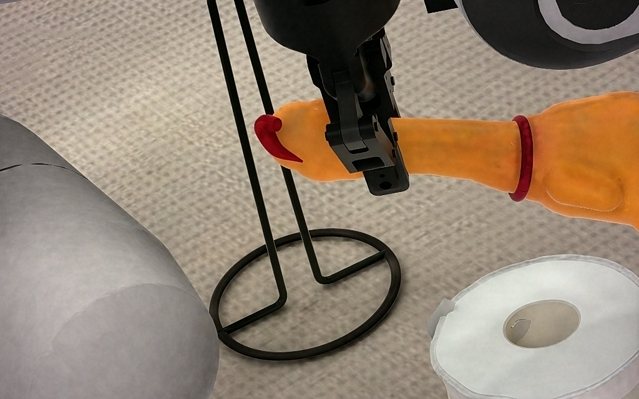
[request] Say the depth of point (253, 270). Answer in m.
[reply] 1.71 meters
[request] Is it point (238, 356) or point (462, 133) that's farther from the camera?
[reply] Point (238, 356)
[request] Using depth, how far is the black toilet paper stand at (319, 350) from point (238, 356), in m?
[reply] 0.06 meters
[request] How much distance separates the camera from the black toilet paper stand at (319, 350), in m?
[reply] 1.62 meters
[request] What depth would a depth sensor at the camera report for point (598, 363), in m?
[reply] 1.40 meters
